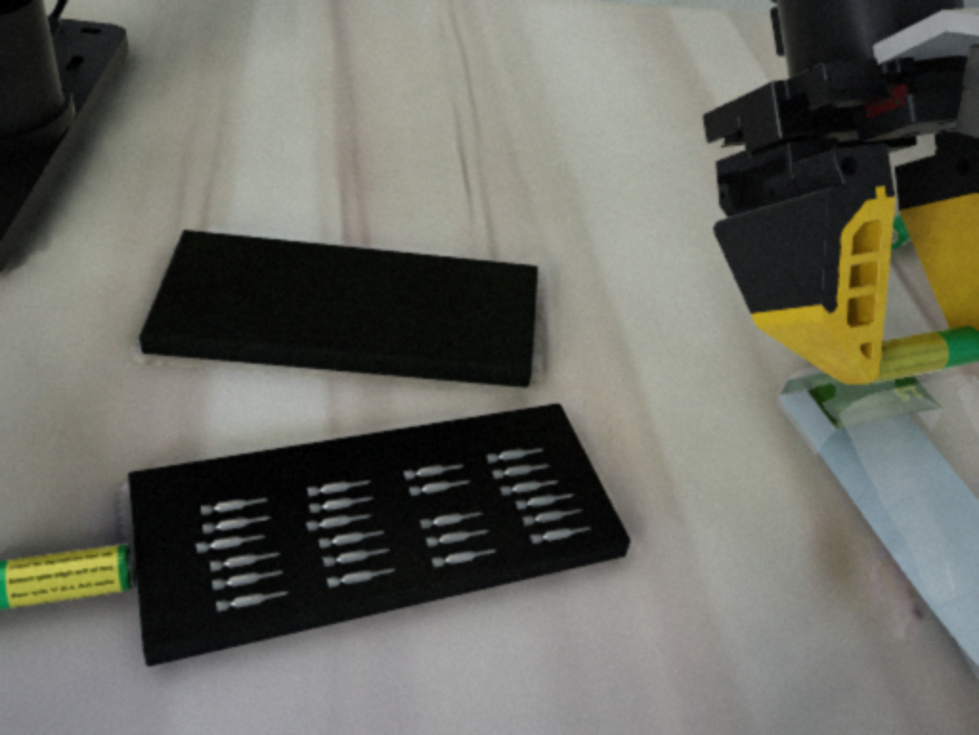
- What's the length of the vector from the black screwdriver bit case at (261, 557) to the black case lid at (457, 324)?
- 124 mm
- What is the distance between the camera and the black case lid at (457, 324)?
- 375 mm
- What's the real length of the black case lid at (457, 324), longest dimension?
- 143 mm
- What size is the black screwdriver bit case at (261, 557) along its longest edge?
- 146 mm
